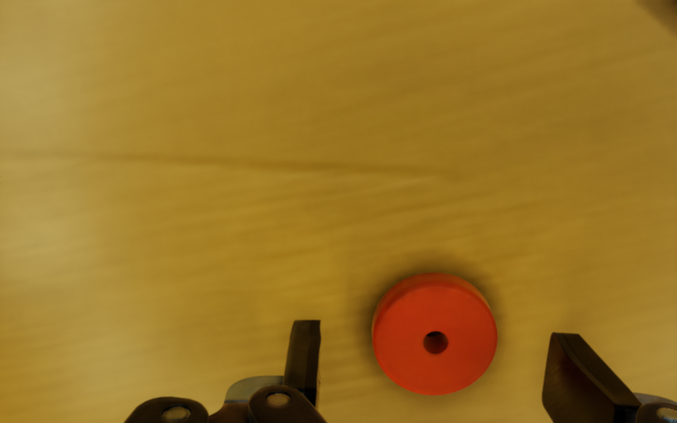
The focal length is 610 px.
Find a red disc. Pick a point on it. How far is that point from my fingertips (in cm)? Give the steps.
Where the fingertips would meet: at (429, 350), depth ≈ 16.9 cm
Red disc: at (460, 342), depth ≈ 17.9 cm
Ahead = object depth − fingertip depth = 17.9 − 16.9 = 1.0 cm
Right of the fingertips ≈ 1.1 cm
Down from the fingertips ≈ 0.0 cm
Distance = √(ahead² + right² + down²) = √(1.0² + 1.1² + 0.0²) = 1.5 cm
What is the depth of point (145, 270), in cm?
18.3
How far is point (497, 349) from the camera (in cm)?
19.0
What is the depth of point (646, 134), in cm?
17.4
